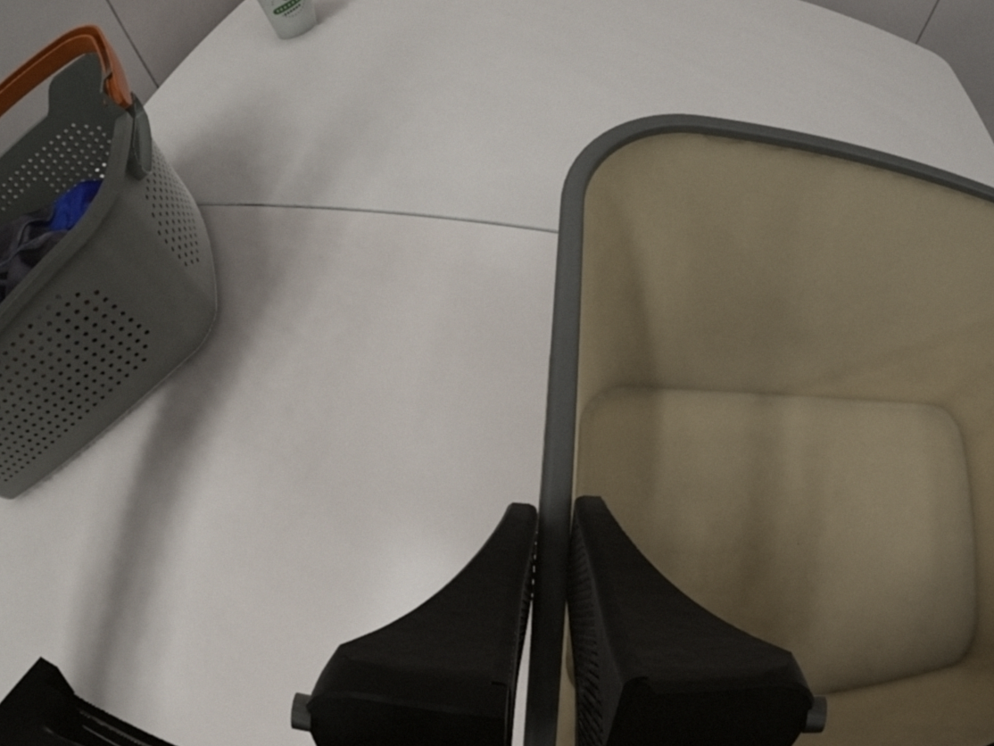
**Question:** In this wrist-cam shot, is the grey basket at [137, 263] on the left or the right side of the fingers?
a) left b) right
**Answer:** a

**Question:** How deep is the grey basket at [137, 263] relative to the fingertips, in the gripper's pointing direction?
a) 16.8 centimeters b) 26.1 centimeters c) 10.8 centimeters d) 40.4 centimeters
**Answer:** a

